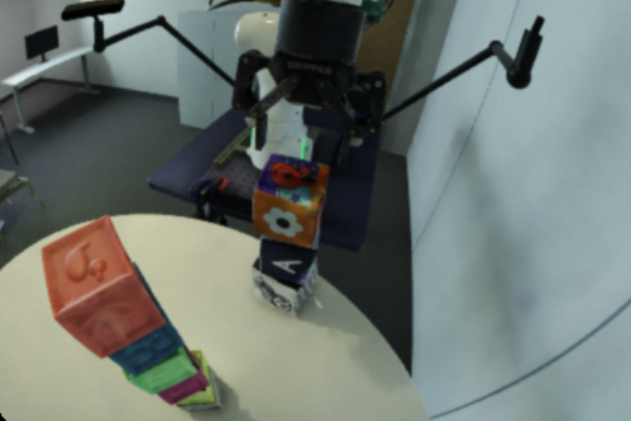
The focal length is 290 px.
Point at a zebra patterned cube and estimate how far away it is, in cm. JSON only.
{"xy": [280, 262], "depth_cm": 37.0}
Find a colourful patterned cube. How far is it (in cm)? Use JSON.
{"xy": [284, 203], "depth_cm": 30.9}
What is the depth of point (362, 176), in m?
0.867
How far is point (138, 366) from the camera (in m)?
0.143
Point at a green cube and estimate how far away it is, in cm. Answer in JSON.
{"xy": [163, 376], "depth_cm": 16.8}
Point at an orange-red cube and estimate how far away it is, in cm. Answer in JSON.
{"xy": [104, 319], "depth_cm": 10.5}
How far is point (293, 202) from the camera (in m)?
0.307
